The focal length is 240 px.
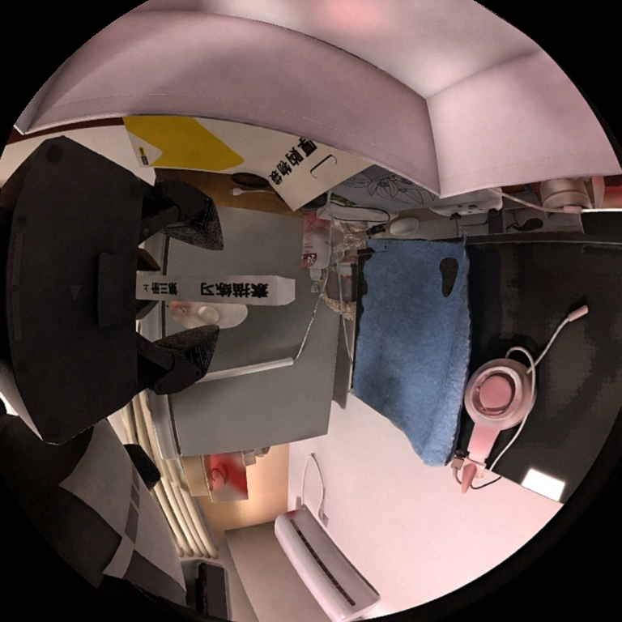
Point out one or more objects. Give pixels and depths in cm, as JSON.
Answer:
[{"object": "blue towel", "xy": [398, 342], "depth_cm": 40.3}, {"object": "thick white book", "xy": [270, 296], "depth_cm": 18.0}, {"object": "pink headset", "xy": [509, 398], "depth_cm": 19.5}, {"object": "light bar", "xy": [287, 360], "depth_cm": 60.6}]

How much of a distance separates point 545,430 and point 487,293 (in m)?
0.206

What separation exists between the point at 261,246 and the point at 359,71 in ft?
1.572

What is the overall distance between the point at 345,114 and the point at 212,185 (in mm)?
357

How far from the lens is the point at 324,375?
0.688 metres

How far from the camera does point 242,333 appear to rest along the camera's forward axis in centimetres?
56.4

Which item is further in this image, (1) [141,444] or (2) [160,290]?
(1) [141,444]

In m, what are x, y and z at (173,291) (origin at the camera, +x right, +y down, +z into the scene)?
(-0.118, -0.017, 0.185)

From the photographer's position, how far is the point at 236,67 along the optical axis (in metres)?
0.076

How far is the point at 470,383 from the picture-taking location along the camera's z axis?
9.82 inches

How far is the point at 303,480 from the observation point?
1.063 m

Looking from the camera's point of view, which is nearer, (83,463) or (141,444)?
(83,463)

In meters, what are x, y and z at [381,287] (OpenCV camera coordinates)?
(0.141, -0.047, 0.465)

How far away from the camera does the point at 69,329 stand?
40mm

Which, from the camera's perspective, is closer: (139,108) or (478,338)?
(139,108)

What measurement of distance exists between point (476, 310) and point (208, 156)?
0.435 metres

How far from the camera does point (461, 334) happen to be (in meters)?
0.258

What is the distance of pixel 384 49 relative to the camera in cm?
9.3
